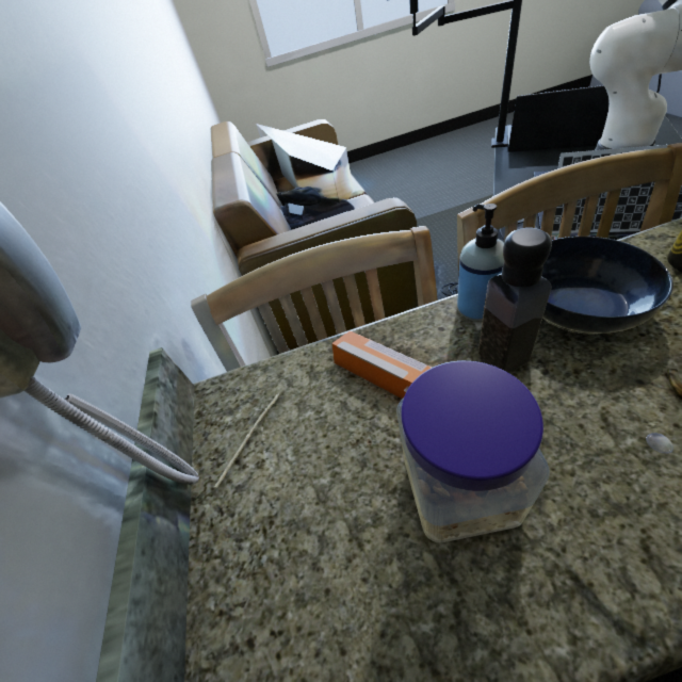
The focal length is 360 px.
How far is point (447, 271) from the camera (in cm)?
216.3
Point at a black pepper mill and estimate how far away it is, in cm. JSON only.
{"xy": [505, 328], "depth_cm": 44.8}
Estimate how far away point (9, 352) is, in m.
0.261
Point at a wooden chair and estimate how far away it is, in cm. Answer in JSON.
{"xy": [253, 290], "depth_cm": 68.7}
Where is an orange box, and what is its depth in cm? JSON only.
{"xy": [380, 360], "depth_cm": 52.2}
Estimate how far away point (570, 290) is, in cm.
58.2
